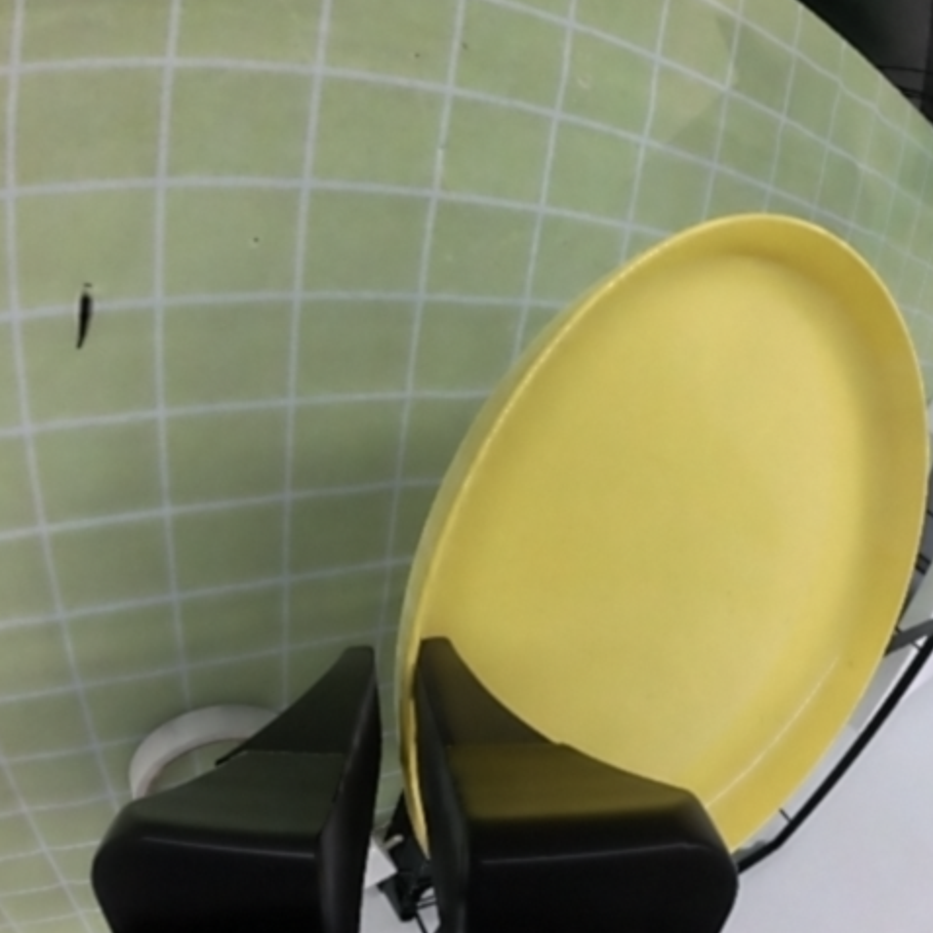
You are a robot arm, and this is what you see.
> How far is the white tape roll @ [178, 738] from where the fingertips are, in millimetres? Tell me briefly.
201 millimetres, roughly.
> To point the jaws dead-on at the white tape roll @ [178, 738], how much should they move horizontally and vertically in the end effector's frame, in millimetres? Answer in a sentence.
The gripper should go 103 millimetres left and 113 millimetres down.
